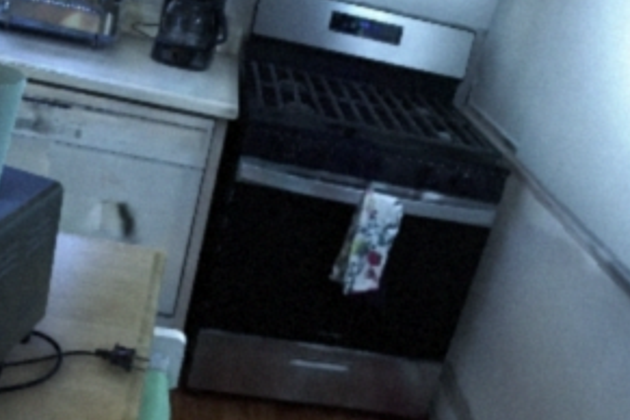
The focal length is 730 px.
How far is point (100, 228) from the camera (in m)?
2.090
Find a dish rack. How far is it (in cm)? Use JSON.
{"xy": [44, 11], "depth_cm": 209.7}
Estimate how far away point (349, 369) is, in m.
2.218
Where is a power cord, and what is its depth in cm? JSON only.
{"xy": [120, 360], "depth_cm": 87.1}
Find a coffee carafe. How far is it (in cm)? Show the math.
Pixel: (178, 27)
Endpoints: (162, 20), (227, 20)
Span in pixels = 227 − 162 = 65 px
Actual span ≈ 19.5 cm
Distance from the camera = focal length × actual span ÷ span in pixels = 730 × 19.5 ÷ 65 = 219.0 cm
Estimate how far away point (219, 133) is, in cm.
202.2
